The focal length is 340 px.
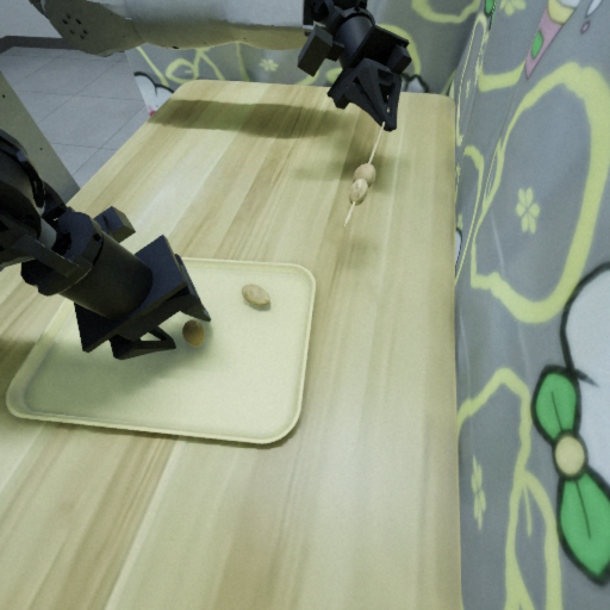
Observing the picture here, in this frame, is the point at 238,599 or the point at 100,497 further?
the point at 100,497

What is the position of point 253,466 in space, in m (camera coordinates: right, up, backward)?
(-0.048, -0.149, -0.314)

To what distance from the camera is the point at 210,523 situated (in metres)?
0.289

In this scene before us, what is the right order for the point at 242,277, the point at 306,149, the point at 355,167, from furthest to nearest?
the point at 306,149, the point at 355,167, the point at 242,277

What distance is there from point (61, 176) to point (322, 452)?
0.602m

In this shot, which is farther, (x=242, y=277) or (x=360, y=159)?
(x=360, y=159)

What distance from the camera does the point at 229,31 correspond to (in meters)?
0.518

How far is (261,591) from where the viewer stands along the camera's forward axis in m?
0.262

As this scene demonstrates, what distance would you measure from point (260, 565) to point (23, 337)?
36.9 cm

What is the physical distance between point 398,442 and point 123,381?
0.290m

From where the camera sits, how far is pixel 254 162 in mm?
595

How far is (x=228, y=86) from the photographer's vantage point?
0.772m

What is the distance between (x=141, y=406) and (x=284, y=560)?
0.644 ft

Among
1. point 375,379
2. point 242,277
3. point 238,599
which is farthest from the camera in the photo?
point 242,277

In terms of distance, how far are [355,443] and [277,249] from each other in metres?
0.271

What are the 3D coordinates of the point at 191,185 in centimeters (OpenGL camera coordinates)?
(-18.9, 19.9, -56.4)

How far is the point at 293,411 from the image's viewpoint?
13.16 inches

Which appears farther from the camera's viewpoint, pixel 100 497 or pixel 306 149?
pixel 306 149

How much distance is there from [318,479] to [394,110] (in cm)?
45.6

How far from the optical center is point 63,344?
393mm

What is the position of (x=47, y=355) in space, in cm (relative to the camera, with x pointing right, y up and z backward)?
(-29.3, -5.8, -38.6)

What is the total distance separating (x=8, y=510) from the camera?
30.1cm

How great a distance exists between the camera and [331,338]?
0.387 meters
